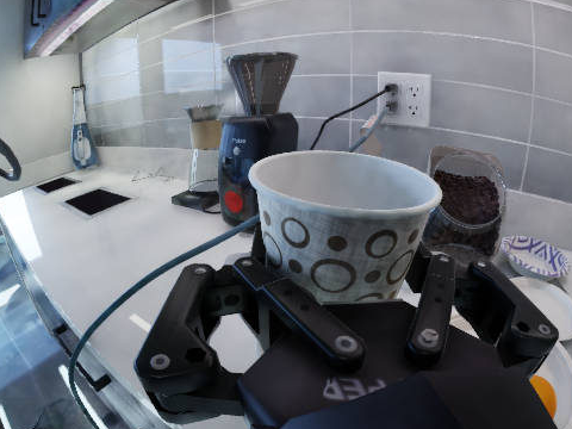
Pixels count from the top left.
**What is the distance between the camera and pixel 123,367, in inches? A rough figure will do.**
10

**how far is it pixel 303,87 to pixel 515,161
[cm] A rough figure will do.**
51

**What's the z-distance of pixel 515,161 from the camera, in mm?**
475

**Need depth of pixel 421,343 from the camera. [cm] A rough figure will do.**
7

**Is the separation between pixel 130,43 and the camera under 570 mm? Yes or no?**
No.

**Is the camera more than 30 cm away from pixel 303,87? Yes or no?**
Yes.

